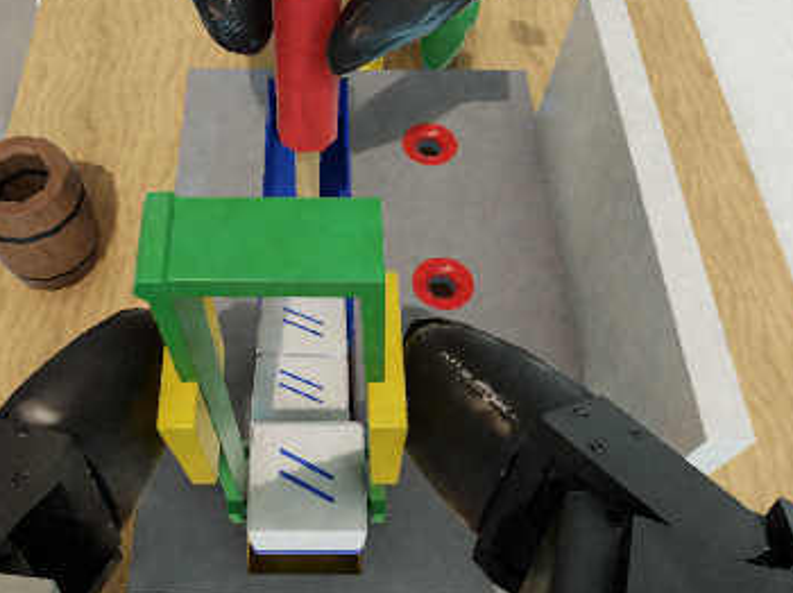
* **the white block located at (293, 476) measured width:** 0.026 m
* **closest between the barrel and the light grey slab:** the light grey slab
